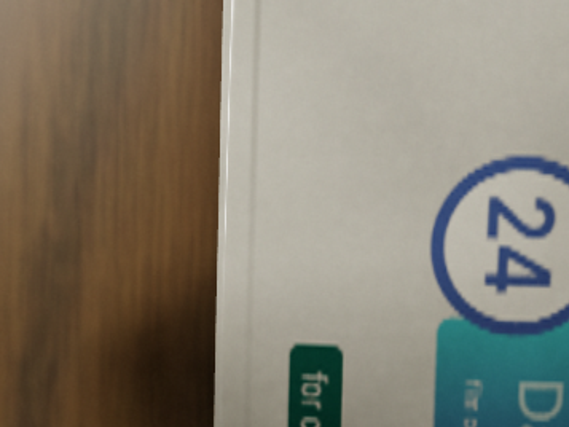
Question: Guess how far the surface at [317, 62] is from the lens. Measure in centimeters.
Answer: Approximately 8.2 cm.

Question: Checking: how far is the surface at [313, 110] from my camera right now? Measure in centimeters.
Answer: Somewhere near 8.2 cm.

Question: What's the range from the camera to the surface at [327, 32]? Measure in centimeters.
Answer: The camera is 8.2 cm from the surface at [327, 32].

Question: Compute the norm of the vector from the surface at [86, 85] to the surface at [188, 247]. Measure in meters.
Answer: 0.023 m

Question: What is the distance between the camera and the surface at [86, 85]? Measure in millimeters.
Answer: The camera is 110 mm from the surface at [86, 85].

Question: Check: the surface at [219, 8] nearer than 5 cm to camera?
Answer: nope

